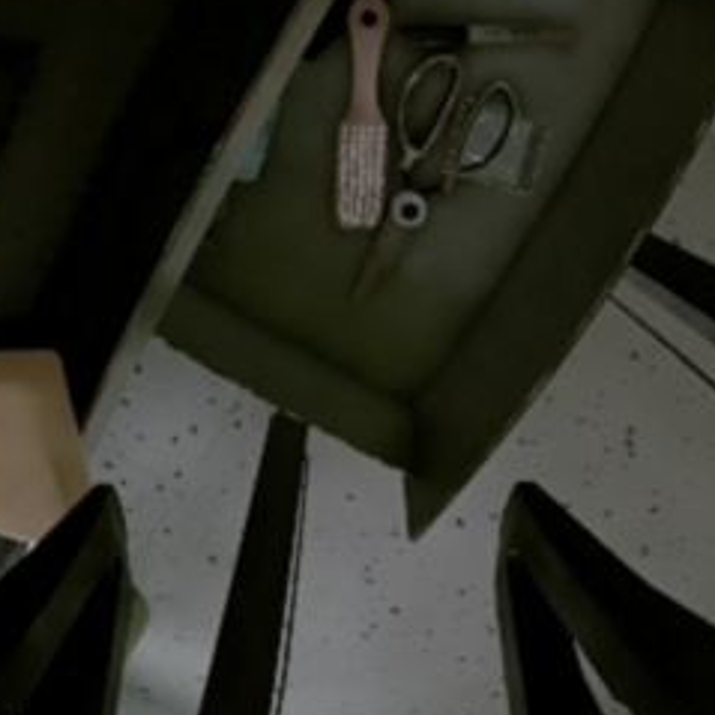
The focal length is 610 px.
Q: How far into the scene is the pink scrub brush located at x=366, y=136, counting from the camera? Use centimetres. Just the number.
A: 37.9
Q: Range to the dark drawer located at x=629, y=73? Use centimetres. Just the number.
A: 36.0
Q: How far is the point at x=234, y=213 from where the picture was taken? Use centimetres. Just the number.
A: 40.8
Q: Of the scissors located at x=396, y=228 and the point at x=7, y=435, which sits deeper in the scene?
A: scissors located at x=396, y=228
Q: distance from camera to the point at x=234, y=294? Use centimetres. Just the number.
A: 43.3
